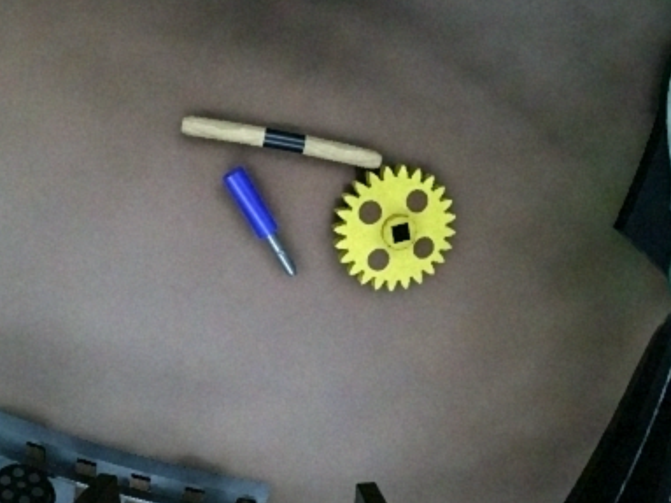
- the wooden rod at <223, 130> to the spot at pixel <353, 311> dist (cm): 13.7
- the blue cylinder at <254, 209> z distance from camera (cm): 22.7
- further back: the wooden rod at <223, 130> or the gear at <421, 226>: gear
- nearest pick (the spot at pixel <654, 233>, the black wheelset at <18, 500>): black wheelset at <18, 500>
- the spot at pixel <353, 311> depth value (cm): 27.4
- estimated depth of the spot at pixel <566, 403> (cm): 35.5
- the spot at pixel <202, 97> depth (from camera) (cm): 21.6
